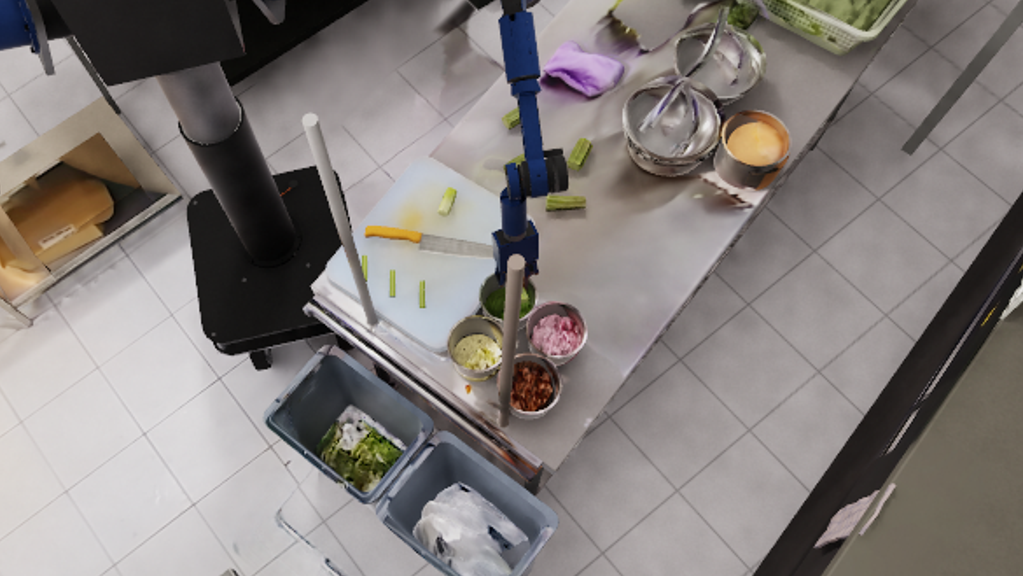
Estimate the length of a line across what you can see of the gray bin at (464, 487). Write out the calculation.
Actual span ≈ 39.5 cm
Edge pixels: (405, 467), (531, 570)
Span in the image = √((531 - 405)² + (570 - 467)²) = 163 px
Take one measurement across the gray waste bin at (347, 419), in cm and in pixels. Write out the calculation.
Actual span ≈ 28.1 cm
Edge pixels: (316, 467), (381, 380)
Span in the image = √((381 - 316)² + (467 - 380)²) = 109 px
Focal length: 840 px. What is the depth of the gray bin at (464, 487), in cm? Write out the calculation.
Distance from the camera = focal length · actual span / span in the image = 840 · 39.5 / 163 = 203.6 cm
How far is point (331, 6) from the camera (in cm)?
297.8
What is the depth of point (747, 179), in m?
1.900
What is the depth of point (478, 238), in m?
1.926
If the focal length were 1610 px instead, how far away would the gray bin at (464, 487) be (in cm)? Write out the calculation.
Distance from the camera = focal length · actual span / span in the image = 1610 · 39.5 / 163 = 390.2 cm
